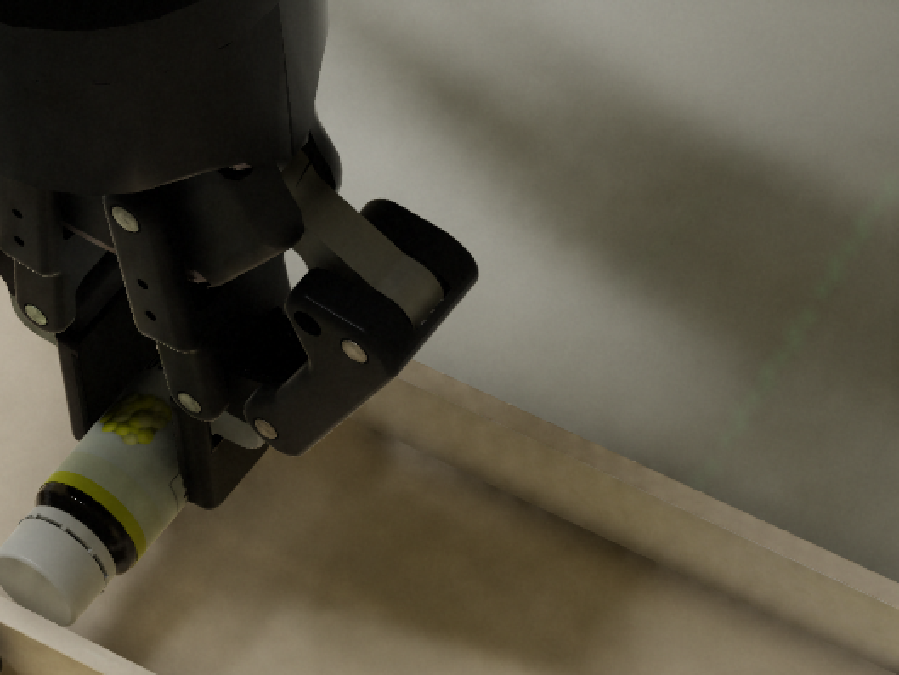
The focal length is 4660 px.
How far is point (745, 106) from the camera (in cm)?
97.6
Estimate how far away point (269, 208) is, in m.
0.80
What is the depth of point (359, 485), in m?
0.93
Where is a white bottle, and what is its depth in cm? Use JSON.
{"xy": [135, 478], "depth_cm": 89.1}
